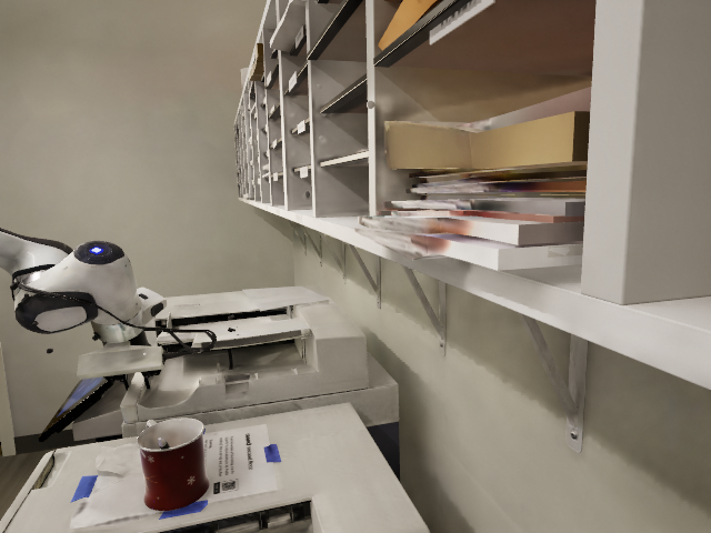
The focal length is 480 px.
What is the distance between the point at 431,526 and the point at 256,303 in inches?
26.84

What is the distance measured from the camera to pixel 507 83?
391mm

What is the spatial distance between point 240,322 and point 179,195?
5.876 ft

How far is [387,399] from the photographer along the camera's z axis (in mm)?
1024

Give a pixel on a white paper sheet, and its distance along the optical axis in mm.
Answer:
(242, 462), 779 mm

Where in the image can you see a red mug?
[164, 469]

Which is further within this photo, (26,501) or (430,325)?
(430,325)

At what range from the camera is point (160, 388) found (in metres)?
1.008

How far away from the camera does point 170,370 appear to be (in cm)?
112.3

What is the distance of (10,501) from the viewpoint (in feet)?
7.517

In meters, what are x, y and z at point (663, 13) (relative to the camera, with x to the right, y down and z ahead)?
(0.089, -0.073, 0.138)

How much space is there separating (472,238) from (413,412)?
41.21 inches

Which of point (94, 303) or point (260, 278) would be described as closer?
point (94, 303)

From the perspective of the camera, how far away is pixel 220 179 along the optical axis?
9.154ft

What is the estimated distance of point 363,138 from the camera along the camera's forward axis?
2.015 ft

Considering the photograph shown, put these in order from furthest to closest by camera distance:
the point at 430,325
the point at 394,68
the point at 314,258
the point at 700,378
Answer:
the point at 314,258, the point at 430,325, the point at 394,68, the point at 700,378

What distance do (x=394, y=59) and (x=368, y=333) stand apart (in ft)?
4.065

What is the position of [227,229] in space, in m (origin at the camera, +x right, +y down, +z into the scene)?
(-0.760, -0.221, 2.842)

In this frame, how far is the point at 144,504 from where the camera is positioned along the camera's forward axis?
68.3 cm
